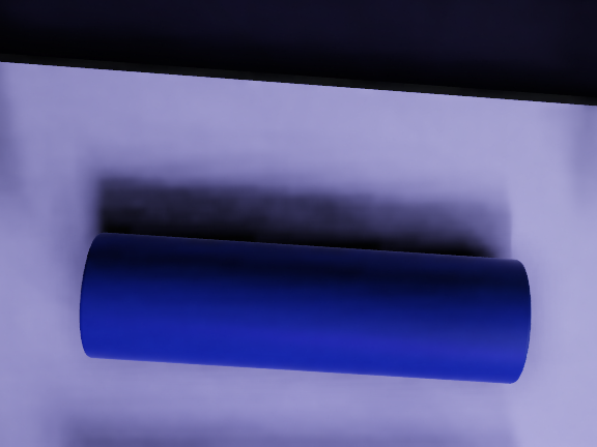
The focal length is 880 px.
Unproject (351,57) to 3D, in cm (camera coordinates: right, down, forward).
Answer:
(0.6, -2.0, 10.7)

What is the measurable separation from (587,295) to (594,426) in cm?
1.9

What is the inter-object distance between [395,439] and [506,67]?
50 millimetres

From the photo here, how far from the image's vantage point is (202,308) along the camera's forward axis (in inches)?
3.75

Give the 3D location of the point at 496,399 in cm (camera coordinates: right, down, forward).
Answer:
(2.6, 2.3, 11.4)

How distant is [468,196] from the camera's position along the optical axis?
0.345ft

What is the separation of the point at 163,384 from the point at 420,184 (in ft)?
0.14

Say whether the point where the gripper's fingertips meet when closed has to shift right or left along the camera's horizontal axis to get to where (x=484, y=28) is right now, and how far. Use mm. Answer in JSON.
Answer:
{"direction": "right", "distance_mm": 22}

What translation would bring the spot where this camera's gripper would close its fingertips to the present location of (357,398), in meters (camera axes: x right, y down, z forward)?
(0.007, 0.004, 0.032)

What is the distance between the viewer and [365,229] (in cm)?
10.7

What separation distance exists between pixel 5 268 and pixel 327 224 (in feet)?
0.13

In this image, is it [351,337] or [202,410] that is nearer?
[351,337]

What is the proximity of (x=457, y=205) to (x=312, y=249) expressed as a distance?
0.063 ft

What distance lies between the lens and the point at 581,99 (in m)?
0.10

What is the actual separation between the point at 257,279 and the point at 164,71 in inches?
1.07

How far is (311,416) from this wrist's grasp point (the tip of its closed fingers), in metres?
0.03

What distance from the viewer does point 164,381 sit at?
0.375 feet

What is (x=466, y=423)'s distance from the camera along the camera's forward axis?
115 millimetres

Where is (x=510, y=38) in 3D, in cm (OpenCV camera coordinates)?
(2.6, -2.2, 10.5)

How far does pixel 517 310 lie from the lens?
95mm

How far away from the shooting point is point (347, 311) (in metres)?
0.10

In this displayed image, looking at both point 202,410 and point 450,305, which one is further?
point 202,410

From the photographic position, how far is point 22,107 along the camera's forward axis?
0.10 metres
